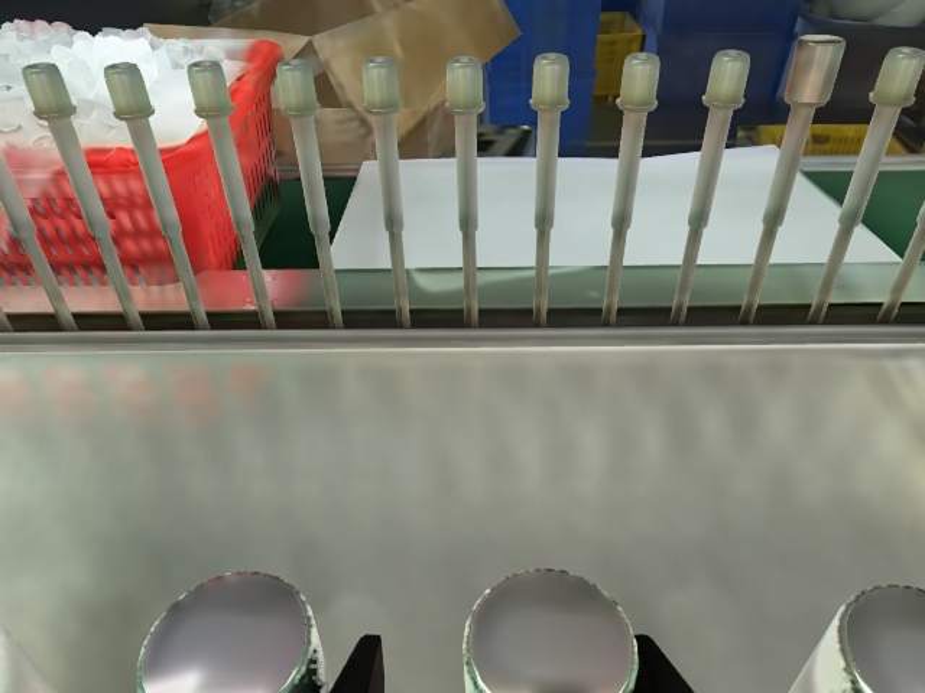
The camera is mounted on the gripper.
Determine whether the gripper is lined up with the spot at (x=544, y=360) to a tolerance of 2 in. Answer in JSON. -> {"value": false}
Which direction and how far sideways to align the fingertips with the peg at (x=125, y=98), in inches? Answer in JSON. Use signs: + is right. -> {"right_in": -8.1}
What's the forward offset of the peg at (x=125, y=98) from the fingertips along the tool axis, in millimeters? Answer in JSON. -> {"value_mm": 340}
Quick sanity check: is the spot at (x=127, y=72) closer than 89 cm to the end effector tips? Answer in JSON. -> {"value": true}
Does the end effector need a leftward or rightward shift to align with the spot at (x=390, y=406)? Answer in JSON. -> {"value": "left"}
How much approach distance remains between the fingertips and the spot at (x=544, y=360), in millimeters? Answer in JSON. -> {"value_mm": 342}
